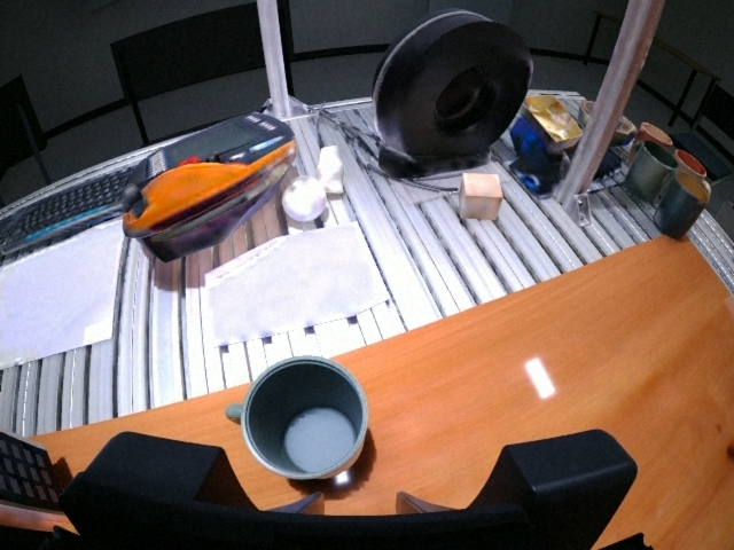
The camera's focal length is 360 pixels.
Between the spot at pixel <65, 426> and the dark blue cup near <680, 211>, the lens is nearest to the spot at pixel <65, 426>.
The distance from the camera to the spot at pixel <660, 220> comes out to 45.3 centimeters.
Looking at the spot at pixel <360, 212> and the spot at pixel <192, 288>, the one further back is the spot at pixel <360, 212>.
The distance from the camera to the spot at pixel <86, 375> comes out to 31.4 centimeters.
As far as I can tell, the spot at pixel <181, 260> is 42.0 centimeters from the camera.
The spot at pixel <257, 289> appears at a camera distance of 37.7 centimeters.
